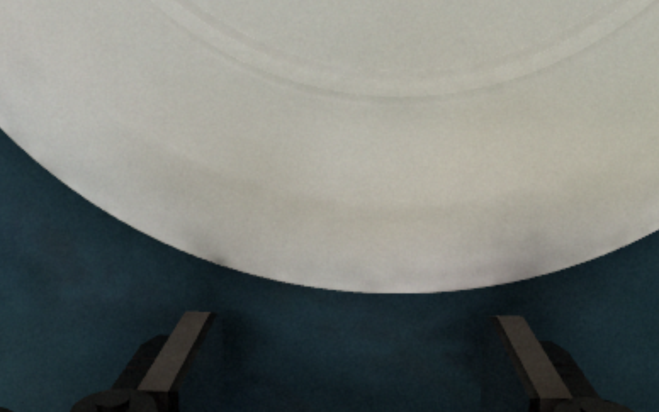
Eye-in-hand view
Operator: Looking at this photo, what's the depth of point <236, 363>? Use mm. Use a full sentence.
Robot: Point <236, 363> has a depth from the camera of 163 millimetres.
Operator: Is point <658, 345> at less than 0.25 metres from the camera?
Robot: yep
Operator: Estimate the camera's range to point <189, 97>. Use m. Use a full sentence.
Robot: Point <189, 97> sits 0.134 metres from the camera.
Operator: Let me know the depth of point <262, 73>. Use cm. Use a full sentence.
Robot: Relative to the camera, point <262, 73> sits at a depth of 12.9 centimetres.
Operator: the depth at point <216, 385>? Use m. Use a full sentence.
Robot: Looking through the camera, point <216, 385> is about 0.150 metres away.
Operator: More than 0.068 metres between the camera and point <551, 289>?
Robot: yep
